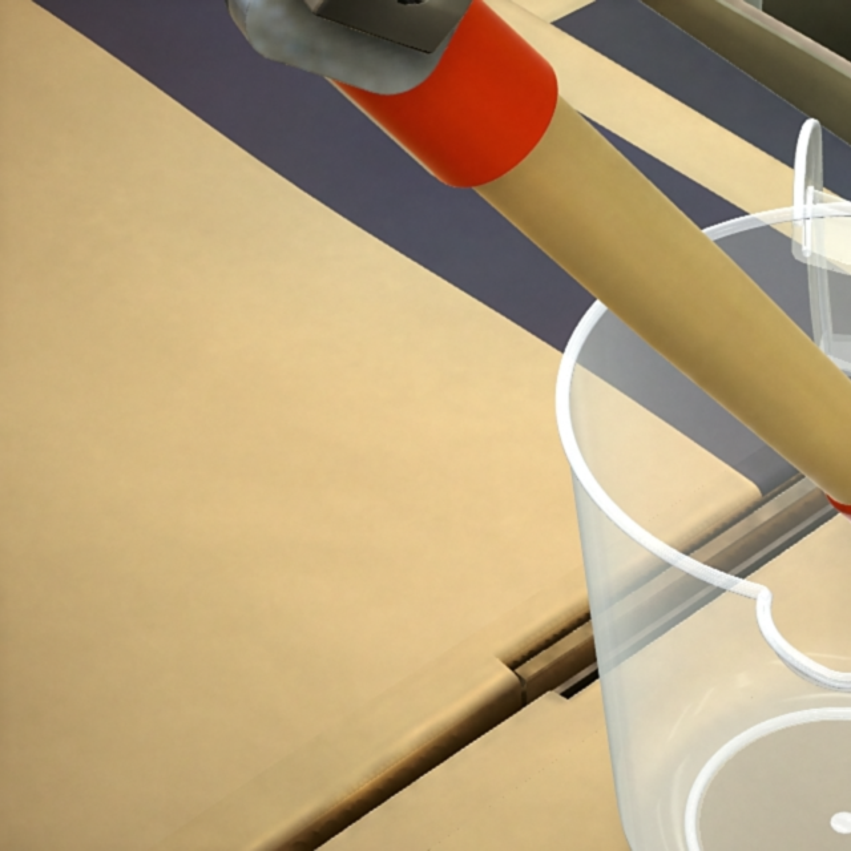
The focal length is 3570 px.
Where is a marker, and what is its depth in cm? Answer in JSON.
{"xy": [613, 234], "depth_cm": 37.6}
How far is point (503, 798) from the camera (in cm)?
53.8
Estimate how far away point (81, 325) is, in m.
0.628
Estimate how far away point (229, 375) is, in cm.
61.7
